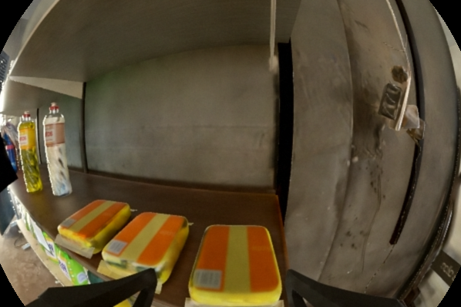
The grey shelf at <119, 15> — how much sideways and how much up or down to line up in millimetres? Tell me briefly. Shift 168 mm left and 302 mm up.
For alignment with the yellow sponge pack at <248, 280>, what lateral step should the arm take in millimetres? Tell me briefly. Something like 23 mm right.
In the gripper frame, what's the up/down move from the current aim to the spot at <279, 85> in millimetres? Tell me briefly. It's 222 mm up.
Left/right offset of the spot at <279, 85> with respect to the end effector in millimetres? Tell me briefly. Around 110 mm right.
How far does the spot at <213, 260> sit from the gripper fingertips in millimetres? Tell me briefly. The gap is 60 mm.
Current distance from fingertips to the spot at <217, 210> in millimetres? Tell me briefly. I'd put it at 217 mm.
i need the depth for the yellow sponge pack at <248, 280>
Give it in millimetres. Tell me briefly. It's roughly 124 mm from the lens.
